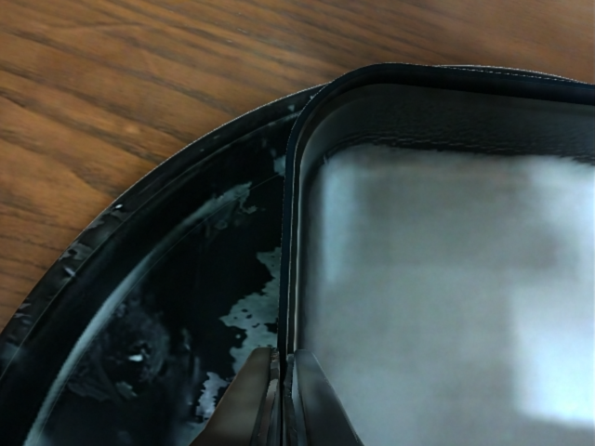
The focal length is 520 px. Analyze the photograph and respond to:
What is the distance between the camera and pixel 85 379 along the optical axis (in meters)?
0.168

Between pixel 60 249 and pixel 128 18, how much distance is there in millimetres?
92

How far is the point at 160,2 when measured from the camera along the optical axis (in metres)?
0.205

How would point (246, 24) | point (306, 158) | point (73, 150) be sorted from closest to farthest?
point (306, 158)
point (73, 150)
point (246, 24)

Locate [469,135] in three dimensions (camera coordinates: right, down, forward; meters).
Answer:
(0.040, -0.021, 0.123)

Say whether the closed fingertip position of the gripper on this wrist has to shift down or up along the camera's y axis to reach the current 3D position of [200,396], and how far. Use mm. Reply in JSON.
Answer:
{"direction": "down", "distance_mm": 28}

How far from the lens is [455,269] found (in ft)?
0.409

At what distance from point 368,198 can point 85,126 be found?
0.117 m

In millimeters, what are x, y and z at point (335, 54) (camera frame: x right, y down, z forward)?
(15, -68, 211)

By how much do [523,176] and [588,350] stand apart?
0.147 feet

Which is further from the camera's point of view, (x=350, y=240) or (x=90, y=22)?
(x=90, y=22)

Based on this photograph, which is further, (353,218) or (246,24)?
(246,24)

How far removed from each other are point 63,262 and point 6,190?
47 mm

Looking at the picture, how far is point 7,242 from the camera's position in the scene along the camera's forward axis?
0.176 metres

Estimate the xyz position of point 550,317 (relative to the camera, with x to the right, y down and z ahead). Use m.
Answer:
(0.061, 0.023, 0.126)

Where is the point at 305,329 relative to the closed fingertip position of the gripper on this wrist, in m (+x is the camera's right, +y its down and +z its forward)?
(0.004, -0.005, 0.017)

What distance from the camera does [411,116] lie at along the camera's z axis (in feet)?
0.383

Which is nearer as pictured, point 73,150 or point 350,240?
point 350,240

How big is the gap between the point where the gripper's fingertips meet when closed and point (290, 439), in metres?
0.036

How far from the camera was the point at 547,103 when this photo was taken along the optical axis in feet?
0.372

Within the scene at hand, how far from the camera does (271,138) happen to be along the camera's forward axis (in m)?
0.179

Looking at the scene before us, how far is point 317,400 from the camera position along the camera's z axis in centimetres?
7.3

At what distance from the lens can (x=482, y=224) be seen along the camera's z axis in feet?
0.423

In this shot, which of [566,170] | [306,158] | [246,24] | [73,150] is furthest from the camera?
[246,24]

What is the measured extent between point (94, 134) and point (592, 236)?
16.3 centimetres

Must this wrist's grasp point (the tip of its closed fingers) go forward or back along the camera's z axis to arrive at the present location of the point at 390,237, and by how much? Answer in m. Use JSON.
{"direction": "forward", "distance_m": 0.027}
